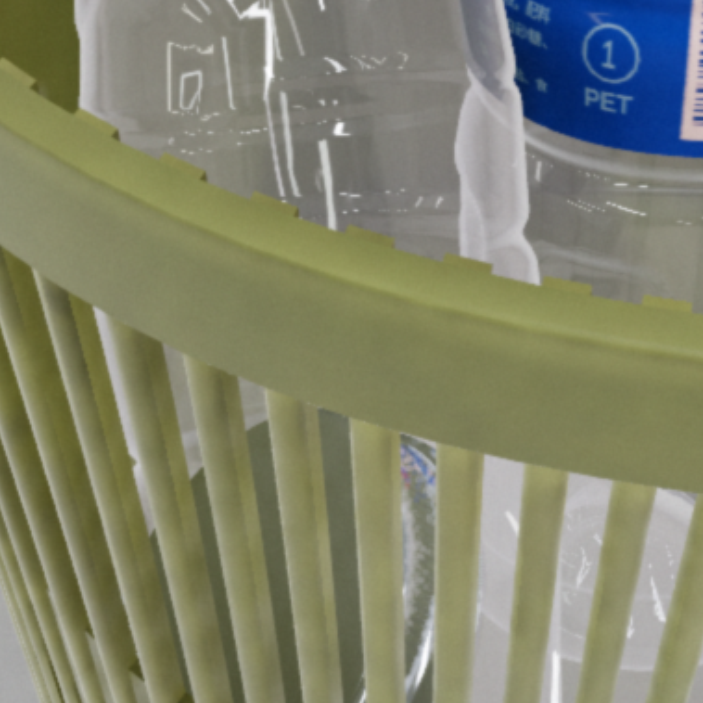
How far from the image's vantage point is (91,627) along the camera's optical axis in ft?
0.86

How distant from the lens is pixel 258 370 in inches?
6.95

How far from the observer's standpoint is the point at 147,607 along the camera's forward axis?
0.24 m

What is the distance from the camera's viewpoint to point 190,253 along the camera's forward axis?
166 mm

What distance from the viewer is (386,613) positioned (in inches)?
8.25

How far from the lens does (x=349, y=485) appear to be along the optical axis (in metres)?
0.32

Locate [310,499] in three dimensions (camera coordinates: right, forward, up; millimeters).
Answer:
(-3, 197, -11)

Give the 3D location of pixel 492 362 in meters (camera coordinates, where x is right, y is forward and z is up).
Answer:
(0.008, 0.164, -0.001)

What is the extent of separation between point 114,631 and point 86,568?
0.047 ft

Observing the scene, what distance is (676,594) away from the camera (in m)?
0.20

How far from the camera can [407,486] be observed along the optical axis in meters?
0.31

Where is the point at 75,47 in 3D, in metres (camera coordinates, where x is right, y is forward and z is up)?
(-0.040, 0.401, 0.044)

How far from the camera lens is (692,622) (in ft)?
0.65
